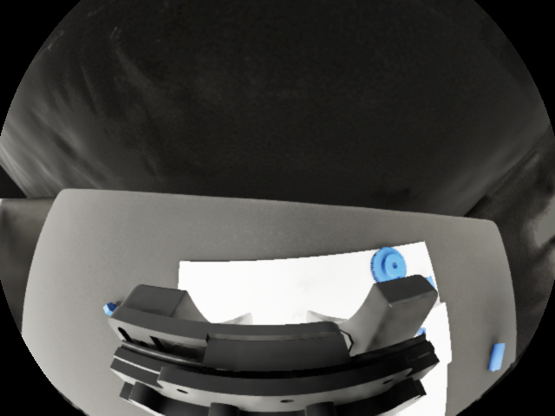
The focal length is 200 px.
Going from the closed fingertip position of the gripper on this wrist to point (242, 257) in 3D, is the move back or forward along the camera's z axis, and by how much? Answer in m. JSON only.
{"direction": "forward", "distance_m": 0.106}

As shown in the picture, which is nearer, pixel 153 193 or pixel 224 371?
pixel 224 371

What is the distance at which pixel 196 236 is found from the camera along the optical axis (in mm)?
260

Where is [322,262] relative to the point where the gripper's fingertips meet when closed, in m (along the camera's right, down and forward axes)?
(0.057, -0.017, 0.104)

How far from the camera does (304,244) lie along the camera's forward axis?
26.6 cm

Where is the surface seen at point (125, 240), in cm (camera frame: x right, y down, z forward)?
(-23.9, 5.1, 24.2)

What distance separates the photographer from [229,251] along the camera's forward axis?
25.3 cm

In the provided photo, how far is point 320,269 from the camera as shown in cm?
24.2

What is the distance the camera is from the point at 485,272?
9.66 inches

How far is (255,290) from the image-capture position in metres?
0.223

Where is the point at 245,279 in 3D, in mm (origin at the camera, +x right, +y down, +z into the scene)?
(-39, 88, 229)

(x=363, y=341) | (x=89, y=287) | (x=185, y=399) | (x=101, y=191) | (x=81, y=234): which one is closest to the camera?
(x=185, y=399)

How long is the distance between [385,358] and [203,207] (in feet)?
0.949

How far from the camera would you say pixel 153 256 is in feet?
0.776

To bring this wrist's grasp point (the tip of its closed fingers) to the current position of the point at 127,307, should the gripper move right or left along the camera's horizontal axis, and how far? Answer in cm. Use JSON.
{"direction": "left", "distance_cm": 4.2}

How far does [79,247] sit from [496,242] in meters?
0.947

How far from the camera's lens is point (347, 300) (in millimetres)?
222

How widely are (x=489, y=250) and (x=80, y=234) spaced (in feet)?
2.918

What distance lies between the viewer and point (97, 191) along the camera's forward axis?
28.2cm

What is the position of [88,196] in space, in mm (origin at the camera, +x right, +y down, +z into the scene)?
(-393, -24, 274)

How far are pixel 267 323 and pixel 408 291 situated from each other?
0.662 ft

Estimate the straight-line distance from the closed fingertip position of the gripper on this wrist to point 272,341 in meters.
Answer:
0.125

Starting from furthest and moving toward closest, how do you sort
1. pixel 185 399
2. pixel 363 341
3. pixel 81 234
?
pixel 81 234, pixel 363 341, pixel 185 399

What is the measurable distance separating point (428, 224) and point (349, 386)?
0.390m

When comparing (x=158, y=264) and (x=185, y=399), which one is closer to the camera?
(x=185, y=399)

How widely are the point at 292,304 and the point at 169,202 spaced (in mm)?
238
